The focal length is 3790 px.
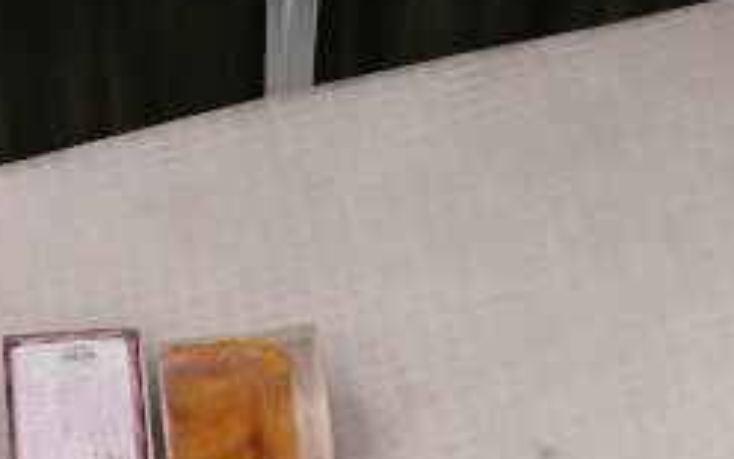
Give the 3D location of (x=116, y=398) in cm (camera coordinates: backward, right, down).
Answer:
(-150.1, -9.9, 6.7)

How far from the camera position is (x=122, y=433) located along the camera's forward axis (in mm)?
1495

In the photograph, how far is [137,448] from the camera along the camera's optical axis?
1.492 metres

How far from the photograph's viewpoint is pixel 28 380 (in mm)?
1504

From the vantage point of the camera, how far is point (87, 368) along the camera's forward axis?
150.7 centimetres

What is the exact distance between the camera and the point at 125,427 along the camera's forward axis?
1496 millimetres

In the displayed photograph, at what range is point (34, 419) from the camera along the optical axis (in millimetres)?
1496

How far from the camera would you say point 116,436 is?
4.902 ft

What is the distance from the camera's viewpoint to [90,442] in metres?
1.493

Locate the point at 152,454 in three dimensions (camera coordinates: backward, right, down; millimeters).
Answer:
(-1536, -87, 91)
